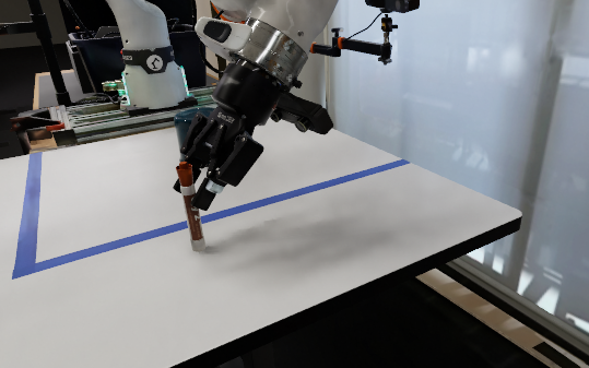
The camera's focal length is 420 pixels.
### Compute the norm of the vector from the point at (432, 182) to the red brown marker at (192, 220). Answer in a sentence.
The 3D distance between the point at (432, 182) and the red brown marker at (192, 220) comes to 395 mm.

### Please tell me the depth of the red brown marker at (192, 220) as seen from the camera. Answer in a sentence.
From where the picture was taken, the red brown marker at (192, 220) is about 530 mm away.

### how far away is the point at (279, 280) from the camera in this shot
Answer in a sentence.
The picture puts the point at (279, 280) at a depth of 485 mm.

### i need the depth for the point at (454, 229)
Answer in a sentence.
The picture puts the point at (454, 229) at a depth of 558 mm.

### the point at (130, 319) vs the point at (460, 217), which is further away
Answer in a sentence.
When the point at (130, 319) and the point at (460, 217) are compared by camera distance, the farther is the point at (460, 217).

### Guess how far the point at (432, 182) is from the lens. Answer in a sentence.
From where the picture was taken, the point at (432, 182) is about 694 mm away.

### What is the depth value of the point at (157, 59)? Answer in a sentence.
The point at (157, 59) has a depth from the camera of 1031 mm.

### What distance is the point at (209, 45) from the camera at? Answer in a sentence.
The point at (209, 45) is at a depth of 532 mm.

